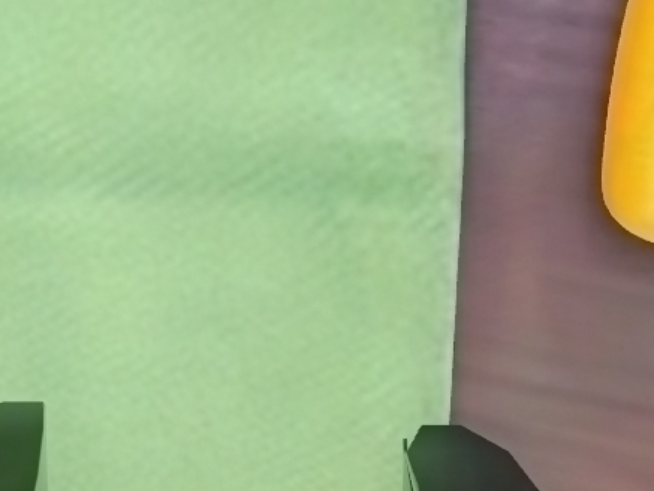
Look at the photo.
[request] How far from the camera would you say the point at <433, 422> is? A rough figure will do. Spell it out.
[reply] eight inches
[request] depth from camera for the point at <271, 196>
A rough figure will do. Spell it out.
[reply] eight inches
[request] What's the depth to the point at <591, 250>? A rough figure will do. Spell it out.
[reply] eight inches
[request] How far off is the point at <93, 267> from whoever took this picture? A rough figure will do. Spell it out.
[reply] eight inches
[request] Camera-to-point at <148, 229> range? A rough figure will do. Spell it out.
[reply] eight inches
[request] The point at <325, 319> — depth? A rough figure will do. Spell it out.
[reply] eight inches
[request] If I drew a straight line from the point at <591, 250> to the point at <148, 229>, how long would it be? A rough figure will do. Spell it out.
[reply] two inches
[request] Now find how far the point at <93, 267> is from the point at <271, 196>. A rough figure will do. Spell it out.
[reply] one inch
